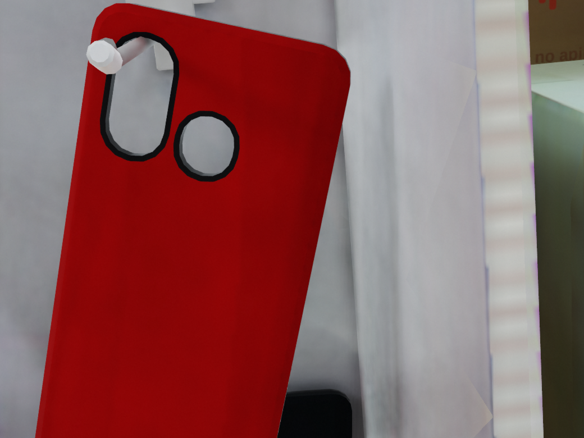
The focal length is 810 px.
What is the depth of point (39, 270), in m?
0.350
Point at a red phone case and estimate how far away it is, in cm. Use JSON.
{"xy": [207, 320], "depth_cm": 24.9}
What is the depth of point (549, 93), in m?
0.714
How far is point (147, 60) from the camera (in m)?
0.337
